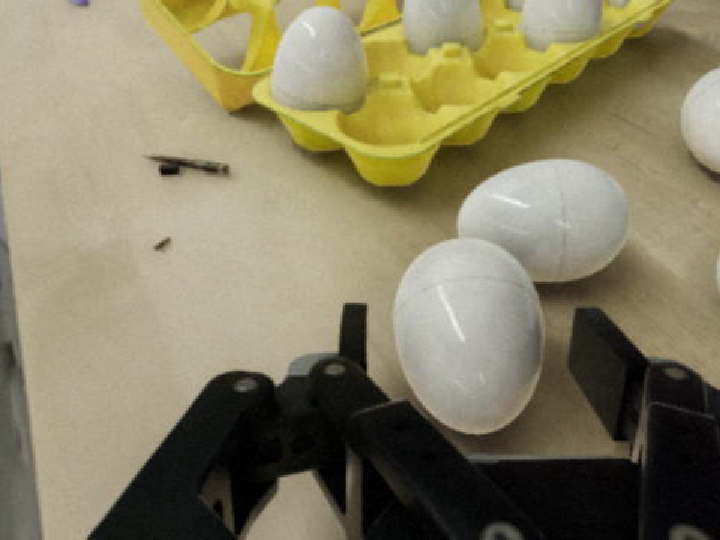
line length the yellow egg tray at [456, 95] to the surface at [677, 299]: 15 cm.
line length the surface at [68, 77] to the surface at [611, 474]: 36 cm.
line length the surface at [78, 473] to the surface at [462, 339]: 12 cm.
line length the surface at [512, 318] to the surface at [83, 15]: 41 cm.
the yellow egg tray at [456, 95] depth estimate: 29 cm.
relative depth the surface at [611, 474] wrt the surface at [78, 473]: -7 cm.
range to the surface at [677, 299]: 20 cm.
